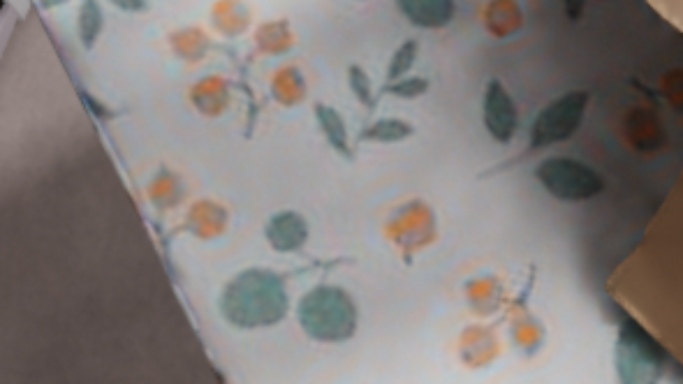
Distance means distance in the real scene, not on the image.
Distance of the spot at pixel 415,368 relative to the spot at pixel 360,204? 3.6 inches.
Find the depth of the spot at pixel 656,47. 35.9 inches.
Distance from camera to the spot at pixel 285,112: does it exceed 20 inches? Yes.
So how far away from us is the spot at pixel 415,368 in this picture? 34.8 inches.
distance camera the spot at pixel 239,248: 35.7 inches.
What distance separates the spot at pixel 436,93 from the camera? 36.1 inches.
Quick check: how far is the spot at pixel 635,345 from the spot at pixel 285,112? 8.7 inches.
